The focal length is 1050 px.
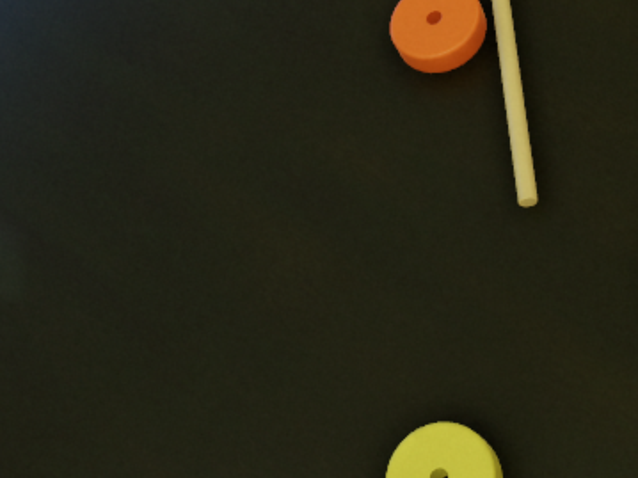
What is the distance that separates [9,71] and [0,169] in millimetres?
48

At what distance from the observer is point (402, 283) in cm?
34.9

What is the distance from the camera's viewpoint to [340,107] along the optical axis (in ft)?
1.277

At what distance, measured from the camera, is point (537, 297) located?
0.328 meters

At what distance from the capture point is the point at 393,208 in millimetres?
362

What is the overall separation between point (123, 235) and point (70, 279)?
0.083ft

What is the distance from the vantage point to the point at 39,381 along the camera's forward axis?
39.1 centimetres

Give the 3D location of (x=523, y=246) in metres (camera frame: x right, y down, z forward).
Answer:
(0.066, 0.002, 0.337)

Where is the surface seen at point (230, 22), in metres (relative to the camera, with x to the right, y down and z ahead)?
(-0.034, -0.086, 0.428)

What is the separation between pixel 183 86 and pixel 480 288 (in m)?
0.155

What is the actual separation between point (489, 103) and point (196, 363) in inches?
5.32

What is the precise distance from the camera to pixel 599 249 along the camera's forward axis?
326mm

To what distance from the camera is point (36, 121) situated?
446mm

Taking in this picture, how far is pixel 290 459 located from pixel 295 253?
7.3cm

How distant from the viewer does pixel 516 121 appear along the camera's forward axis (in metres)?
0.349

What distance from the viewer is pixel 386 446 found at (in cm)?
32.8

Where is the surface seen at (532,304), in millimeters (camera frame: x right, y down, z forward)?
(67, 21, 327)
